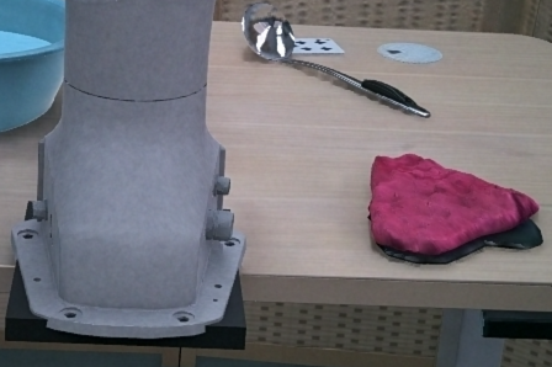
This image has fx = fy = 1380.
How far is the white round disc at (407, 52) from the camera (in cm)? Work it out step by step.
Physical size ≈ 7.8 cm
Opposite edges: (377, 49), (442, 56)
Size in pixels = √((442 − 377)² + (56 − 49)²) = 65 px
Distance from the camera = focal length × physical size / size in pixels = 1380 × 7.8 / 65 = 165.6 cm
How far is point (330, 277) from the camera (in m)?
1.10
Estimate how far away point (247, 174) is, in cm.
129.4
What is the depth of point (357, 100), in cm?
150.5
